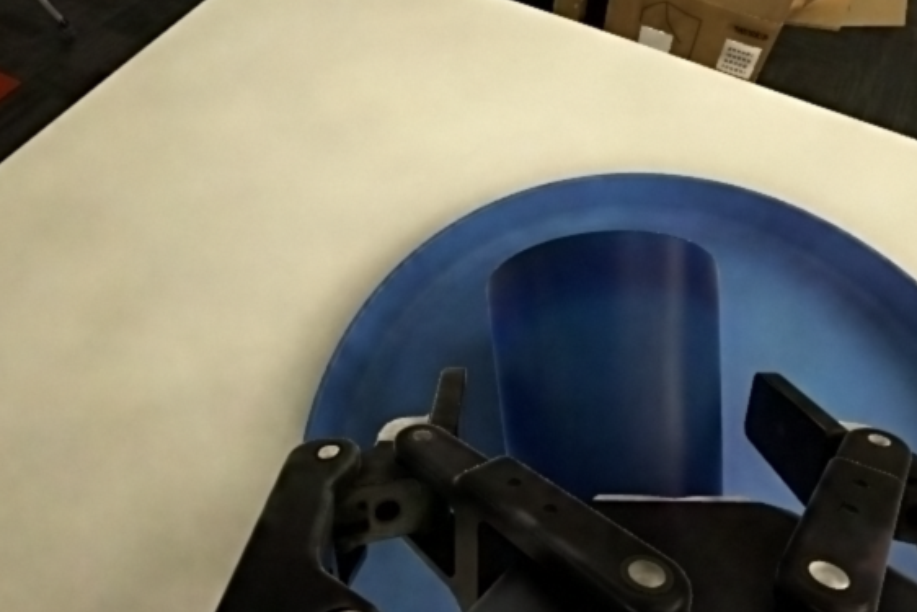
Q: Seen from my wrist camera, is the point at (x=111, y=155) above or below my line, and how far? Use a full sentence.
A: In the end effector's frame, the point at (x=111, y=155)'s up/down displacement from the approach line is 0.066 metres up.
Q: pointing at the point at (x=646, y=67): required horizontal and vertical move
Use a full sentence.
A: Lining up the fingers on the point at (x=646, y=67) means moving them 0.047 metres to the right and 0.110 metres up.
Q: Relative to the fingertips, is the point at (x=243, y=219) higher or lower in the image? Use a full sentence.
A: In the image, the point at (x=243, y=219) appears higher than the fingertips.
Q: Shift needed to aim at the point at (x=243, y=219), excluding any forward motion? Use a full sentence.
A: Centering the claw on the point at (x=243, y=219) means moving it 0.149 metres to the left and 0.040 metres up.
